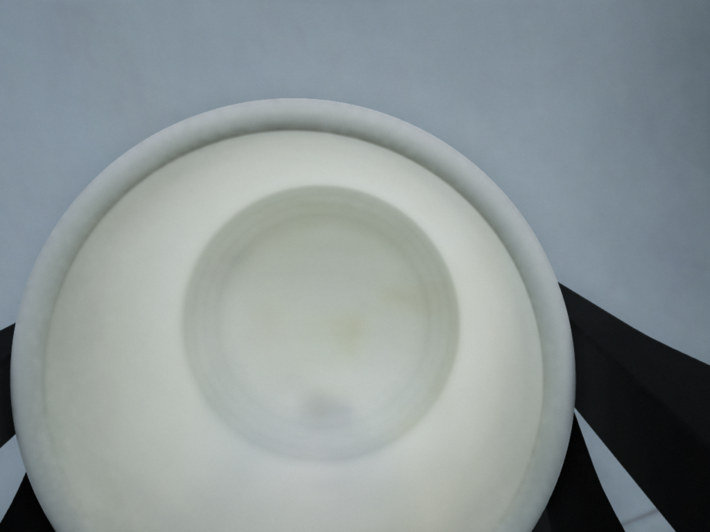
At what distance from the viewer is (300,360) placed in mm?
134

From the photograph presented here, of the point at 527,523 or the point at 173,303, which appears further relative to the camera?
the point at 173,303

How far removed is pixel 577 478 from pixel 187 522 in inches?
2.12

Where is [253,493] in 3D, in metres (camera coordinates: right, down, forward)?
(-0.017, 0.038, 0.108)

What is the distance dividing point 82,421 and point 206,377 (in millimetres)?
50

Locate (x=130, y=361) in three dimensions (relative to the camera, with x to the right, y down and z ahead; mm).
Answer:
(-35, 15, 100)

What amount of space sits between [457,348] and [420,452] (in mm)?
23

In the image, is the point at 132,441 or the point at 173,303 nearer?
the point at 132,441

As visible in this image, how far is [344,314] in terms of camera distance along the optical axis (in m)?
0.13

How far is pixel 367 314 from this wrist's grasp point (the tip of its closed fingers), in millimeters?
28

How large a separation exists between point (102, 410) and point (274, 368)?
0.163 ft

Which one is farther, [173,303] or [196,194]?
[173,303]

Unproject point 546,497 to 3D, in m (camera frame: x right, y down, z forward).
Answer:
(0.021, 0.026, 0.072)

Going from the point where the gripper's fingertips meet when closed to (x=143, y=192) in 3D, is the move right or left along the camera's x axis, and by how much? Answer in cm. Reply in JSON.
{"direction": "left", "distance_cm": 1.8}

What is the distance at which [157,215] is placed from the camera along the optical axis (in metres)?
0.09

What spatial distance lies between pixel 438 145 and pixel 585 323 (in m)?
0.03

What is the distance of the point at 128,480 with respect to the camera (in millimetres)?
86

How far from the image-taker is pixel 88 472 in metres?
0.08

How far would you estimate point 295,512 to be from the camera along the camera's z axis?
104 mm

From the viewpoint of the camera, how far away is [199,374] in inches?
5.10

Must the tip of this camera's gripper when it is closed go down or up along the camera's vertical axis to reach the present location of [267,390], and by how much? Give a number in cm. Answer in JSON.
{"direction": "down", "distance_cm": 2.0}

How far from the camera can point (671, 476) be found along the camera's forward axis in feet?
0.18

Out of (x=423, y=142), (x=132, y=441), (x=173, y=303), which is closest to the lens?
(x=423, y=142)

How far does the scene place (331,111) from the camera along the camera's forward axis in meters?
0.07

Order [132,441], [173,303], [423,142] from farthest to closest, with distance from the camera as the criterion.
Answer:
[173,303] > [132,441] > [423,142]

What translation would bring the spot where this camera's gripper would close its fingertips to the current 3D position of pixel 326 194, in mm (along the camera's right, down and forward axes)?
(1, -20, 22)
